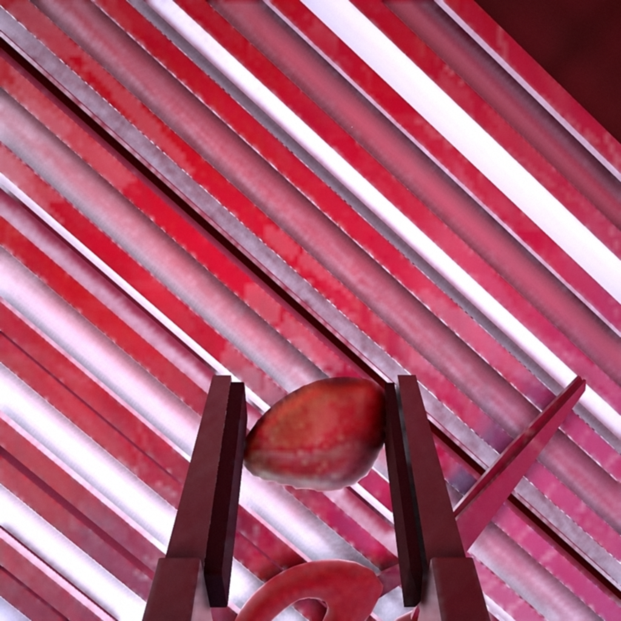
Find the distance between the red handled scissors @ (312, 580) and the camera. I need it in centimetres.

17.6 centimetres

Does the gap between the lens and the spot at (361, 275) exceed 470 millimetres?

no

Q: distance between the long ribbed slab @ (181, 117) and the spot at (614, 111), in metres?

0.156 metres

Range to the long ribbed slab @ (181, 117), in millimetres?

191 millimetres

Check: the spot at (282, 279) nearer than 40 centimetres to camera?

yes

